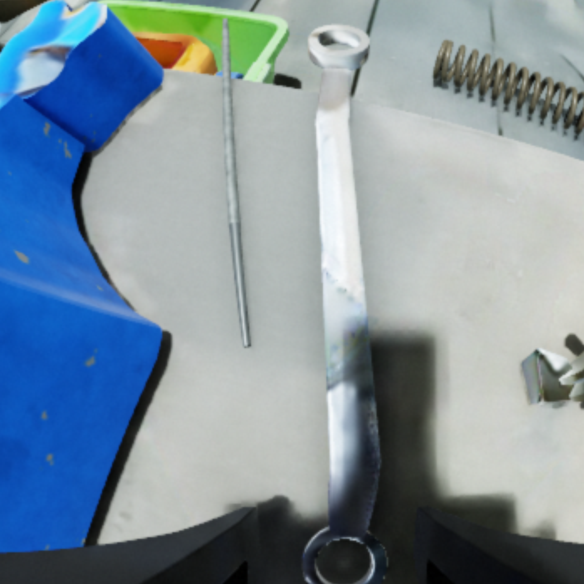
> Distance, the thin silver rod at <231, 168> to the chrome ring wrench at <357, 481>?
0.116 m
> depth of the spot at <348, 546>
0.113 m
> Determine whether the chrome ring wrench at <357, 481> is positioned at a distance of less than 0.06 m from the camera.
No
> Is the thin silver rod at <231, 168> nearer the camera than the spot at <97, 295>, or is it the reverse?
The spot at <97, 295>
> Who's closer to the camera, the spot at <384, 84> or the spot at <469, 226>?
The spot at <469, 226>
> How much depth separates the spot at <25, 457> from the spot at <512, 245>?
0.053 m
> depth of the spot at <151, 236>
0.156 m
